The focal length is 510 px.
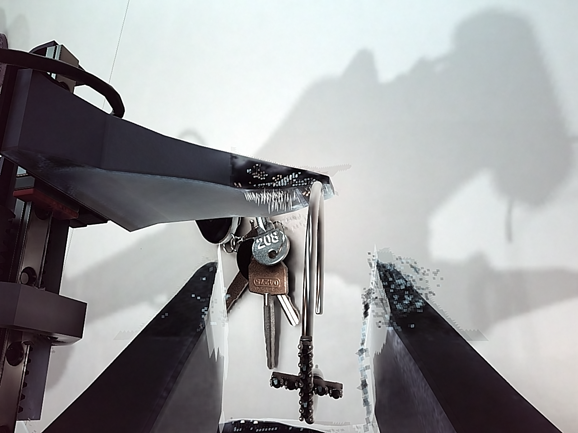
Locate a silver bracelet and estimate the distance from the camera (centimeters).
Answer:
[312, 388], 9.1 centimeters

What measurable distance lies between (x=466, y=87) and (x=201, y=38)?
0.693ft

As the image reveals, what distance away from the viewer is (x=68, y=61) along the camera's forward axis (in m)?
0.162

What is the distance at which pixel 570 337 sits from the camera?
0.623ft

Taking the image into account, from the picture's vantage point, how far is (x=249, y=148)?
321 mm

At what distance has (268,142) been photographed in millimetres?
310

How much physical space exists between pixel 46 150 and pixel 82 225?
2.03 inches

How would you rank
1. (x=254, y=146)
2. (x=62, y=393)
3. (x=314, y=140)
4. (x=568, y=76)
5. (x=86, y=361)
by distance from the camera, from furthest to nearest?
(x=62, y=393)
(x=86, y=361)
(x=254, y=146)
(x=314, y=140)
(x=568, y=76)

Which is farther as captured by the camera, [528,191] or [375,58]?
[375,58]

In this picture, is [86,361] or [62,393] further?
[62,393]

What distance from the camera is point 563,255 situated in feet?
0.634

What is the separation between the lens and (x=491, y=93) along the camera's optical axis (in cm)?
21.6

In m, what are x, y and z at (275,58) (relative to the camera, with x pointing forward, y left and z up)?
(0.310, 0.008, 0.097)

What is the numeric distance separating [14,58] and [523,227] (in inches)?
7.28

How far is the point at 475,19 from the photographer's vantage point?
22.3 centimetres

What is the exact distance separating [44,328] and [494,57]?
0.199 metres

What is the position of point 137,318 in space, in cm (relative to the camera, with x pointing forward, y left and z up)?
(40.0, 12.0, -8.1)

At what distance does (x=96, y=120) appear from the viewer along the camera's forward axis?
0.129 metres
